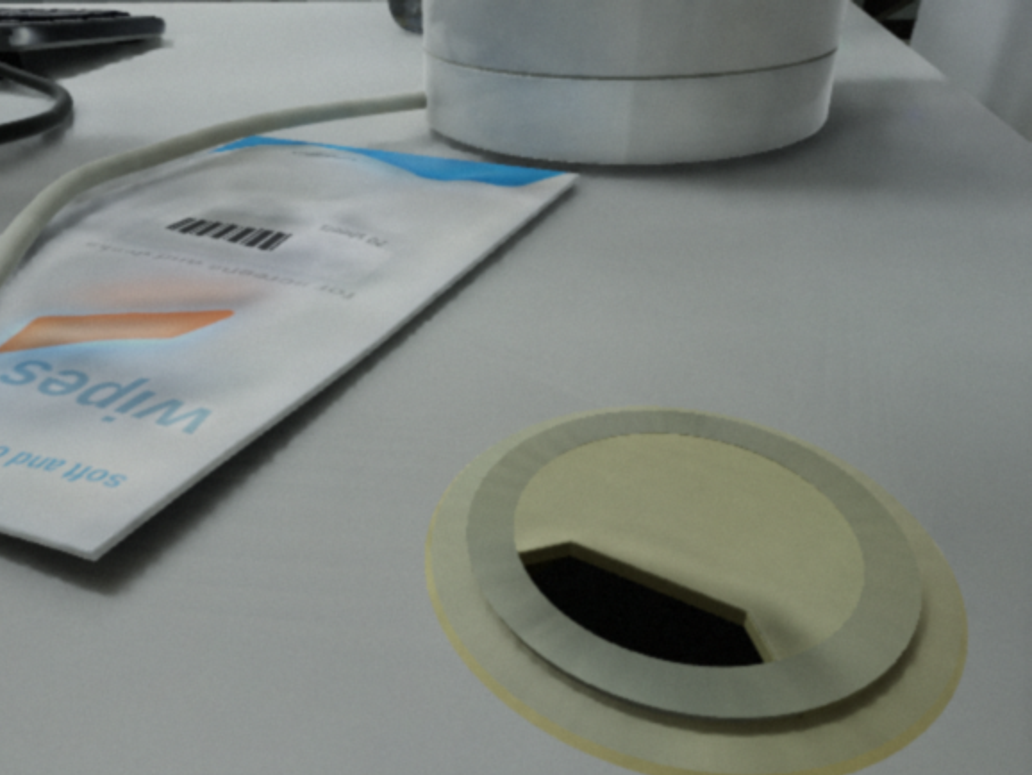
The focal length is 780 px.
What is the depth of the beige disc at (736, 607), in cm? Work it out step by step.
True span ≈ 7.1 cm
Edge pixels: (428, 530), (964, 664)
Span in the image = sqrt((964 - 428)^2 + (664 - 530)^2) = 552 px
Distance = focal length * true span / span in the image = 780 * 7.1 / 552 = 10.0 cm
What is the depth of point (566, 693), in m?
0.092
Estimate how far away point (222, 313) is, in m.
0.167
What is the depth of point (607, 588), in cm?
14.5
